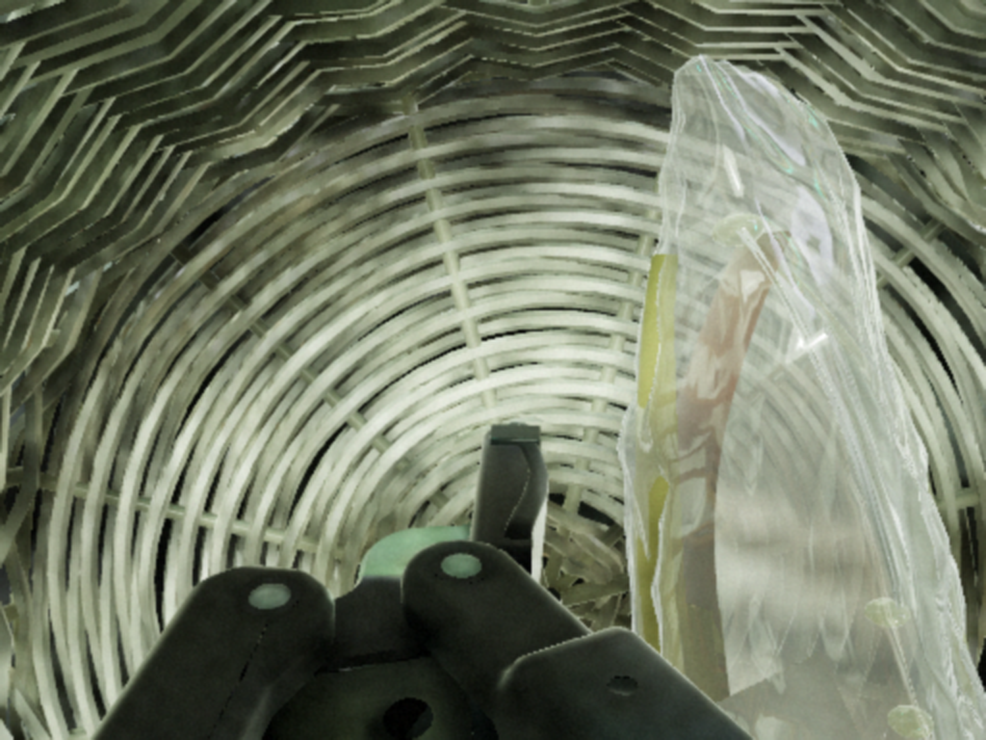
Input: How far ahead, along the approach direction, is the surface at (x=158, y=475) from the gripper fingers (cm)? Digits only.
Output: 2.1
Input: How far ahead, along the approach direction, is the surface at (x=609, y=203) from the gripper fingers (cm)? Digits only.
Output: 3.7
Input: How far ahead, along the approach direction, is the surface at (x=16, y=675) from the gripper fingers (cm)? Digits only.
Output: 0.6
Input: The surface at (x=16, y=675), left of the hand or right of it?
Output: left
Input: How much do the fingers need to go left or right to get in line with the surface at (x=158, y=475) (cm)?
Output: left by 9.7
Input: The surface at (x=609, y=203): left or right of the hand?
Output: left
